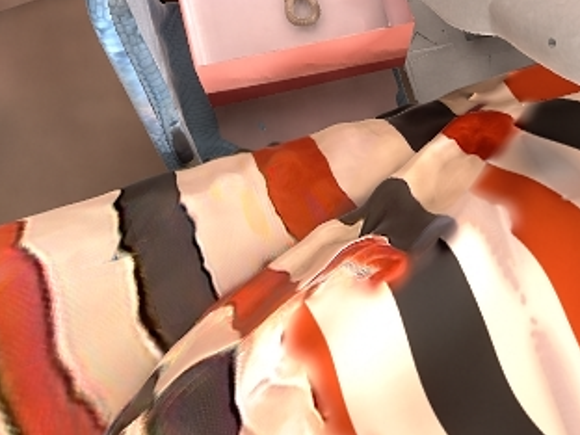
Please report how much more distance separates the camera from the shoe box located at (224, 12) than from the spot at pixel (168, 197). Tell me briefly. By about 25.2 centimetres.
For this image, determine the depth of the spot at pixel (0, 315). Tell me briefly. 112.4 centimetres.
Compute the depth of the spot at pixel (294, 162) in camera coordinates. Tell me briefly. 122.8 centimetres from the camera.
